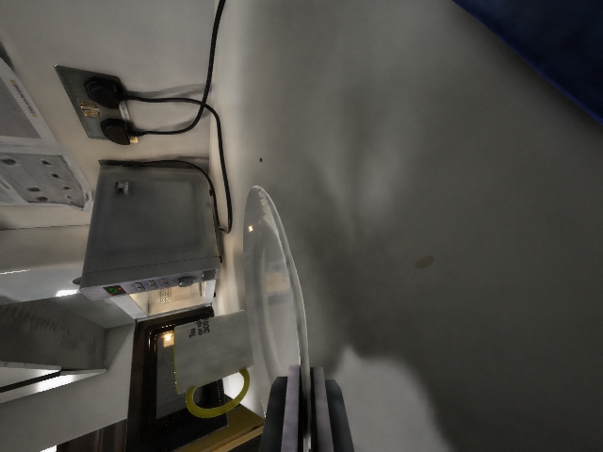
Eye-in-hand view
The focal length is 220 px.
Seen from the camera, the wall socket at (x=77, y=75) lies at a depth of 38 cm.
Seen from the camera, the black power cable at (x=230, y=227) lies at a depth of 38 cm.
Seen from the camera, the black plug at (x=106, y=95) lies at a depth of 40 cm.
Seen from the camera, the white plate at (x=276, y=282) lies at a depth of 17 cm.
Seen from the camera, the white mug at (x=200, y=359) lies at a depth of 27 cm.
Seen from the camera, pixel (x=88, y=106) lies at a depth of 42 cm.
